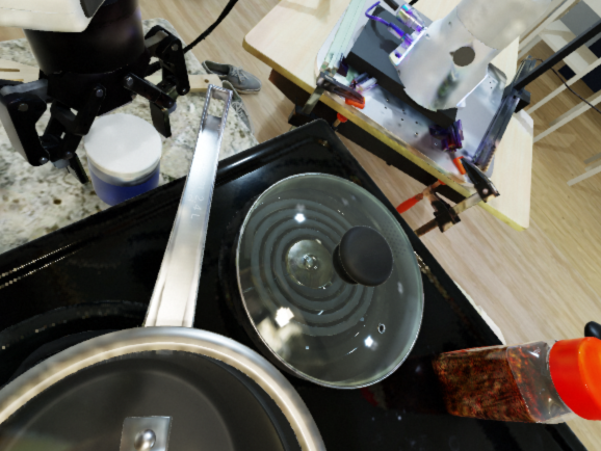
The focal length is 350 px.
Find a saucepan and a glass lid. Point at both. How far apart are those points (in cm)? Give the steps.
Saucepan: pixel (182, 293), depth ≈ 20.7 cm
Glass lid: pixel (305, 259), depth ≈ 30.2 cm
Gap across the image ≈ 7.7 cm
Depth gap = 30.2 - 20.7 = 9.5 cm
Total distance = sqrt(gap across the image^2 + depth gap^2) = sqrt(7.7^2 + 9.5^2) = 12.2 cm
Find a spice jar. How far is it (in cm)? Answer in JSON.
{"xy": [467, 379], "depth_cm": 32.3}
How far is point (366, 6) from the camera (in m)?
0.826
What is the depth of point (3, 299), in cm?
26.2
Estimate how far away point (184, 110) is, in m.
0.465
